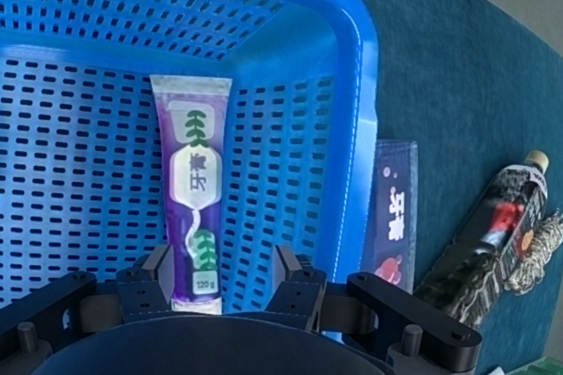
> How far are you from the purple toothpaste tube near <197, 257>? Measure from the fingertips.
6.0 cm
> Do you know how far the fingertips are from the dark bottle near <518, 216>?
34.5 cm
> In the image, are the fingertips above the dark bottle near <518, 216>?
no
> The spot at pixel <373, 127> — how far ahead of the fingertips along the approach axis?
1.7 cm
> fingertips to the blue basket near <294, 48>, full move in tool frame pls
right: 3.8 cm, up: 10.6 cm and forward: 4.5 cm
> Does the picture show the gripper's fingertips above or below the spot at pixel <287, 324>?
above
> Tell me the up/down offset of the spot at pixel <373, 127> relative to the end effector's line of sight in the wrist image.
up: 6.3 cm
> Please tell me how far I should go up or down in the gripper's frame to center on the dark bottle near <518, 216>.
down: 1.9 cm
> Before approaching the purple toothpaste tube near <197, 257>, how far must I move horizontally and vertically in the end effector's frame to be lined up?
left: 1.6 cm and down: 1.2 cm
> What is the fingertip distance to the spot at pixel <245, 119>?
10.4 cm
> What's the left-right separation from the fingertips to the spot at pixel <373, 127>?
right: 7.2 cm
